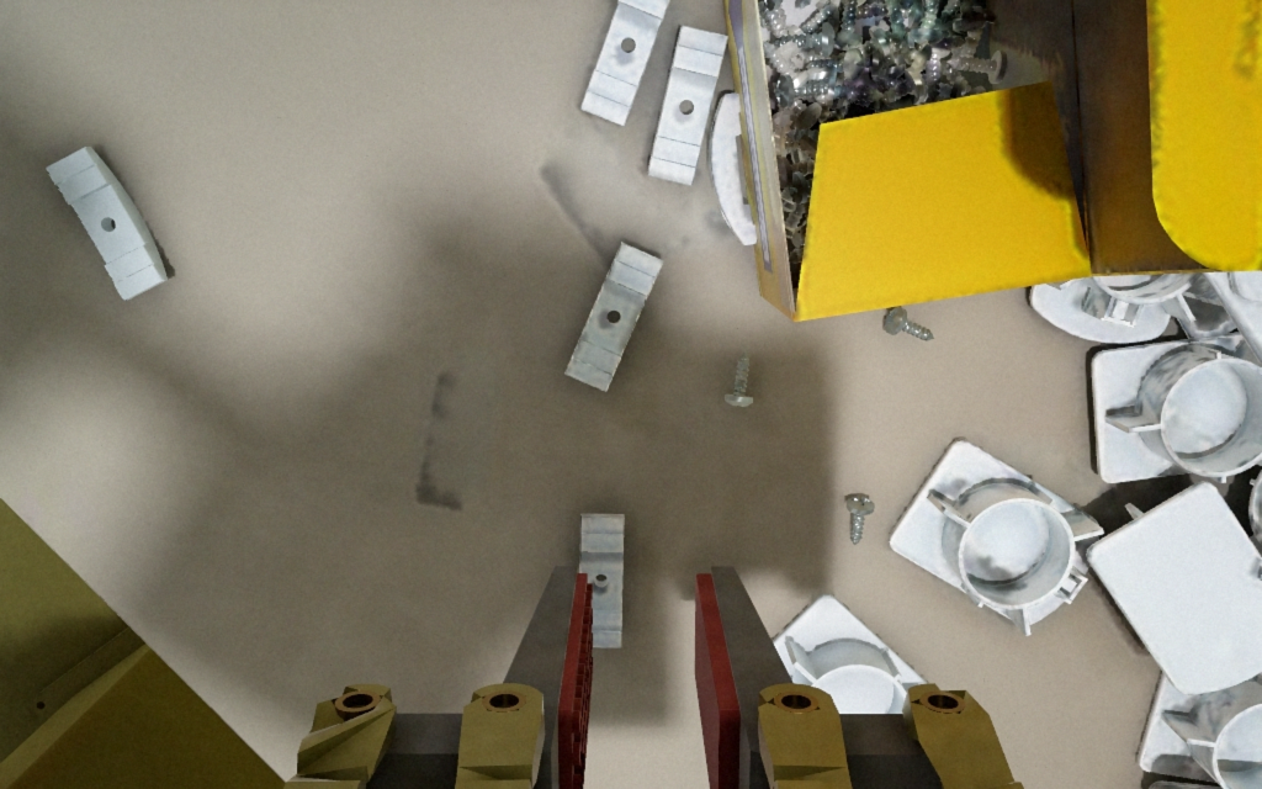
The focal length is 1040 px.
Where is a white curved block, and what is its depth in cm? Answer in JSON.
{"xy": [102, 194], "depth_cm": 21.1}
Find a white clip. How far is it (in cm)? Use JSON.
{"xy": [672, 151], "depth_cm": 21.0}
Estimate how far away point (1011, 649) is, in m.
0.239
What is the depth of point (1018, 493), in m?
0.220
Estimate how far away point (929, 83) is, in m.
0.200
